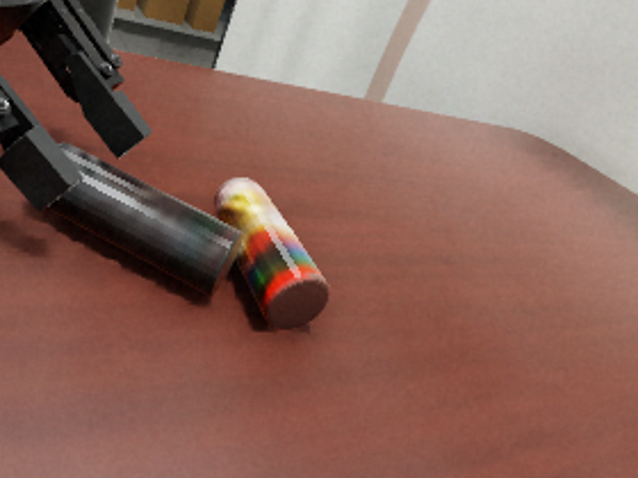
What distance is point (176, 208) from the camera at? ~16.1 centimetres
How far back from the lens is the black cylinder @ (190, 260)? ~15.7 centimetres
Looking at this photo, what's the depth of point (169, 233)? ~15.6 centimetres
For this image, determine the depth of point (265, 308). ~16.2 centimetres
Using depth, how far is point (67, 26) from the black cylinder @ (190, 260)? ~9.5 centimetres
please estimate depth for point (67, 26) ~16.6 centimetres
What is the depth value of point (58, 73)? ~17.4 centimetres
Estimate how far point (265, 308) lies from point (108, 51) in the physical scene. ~11.2 centimetres
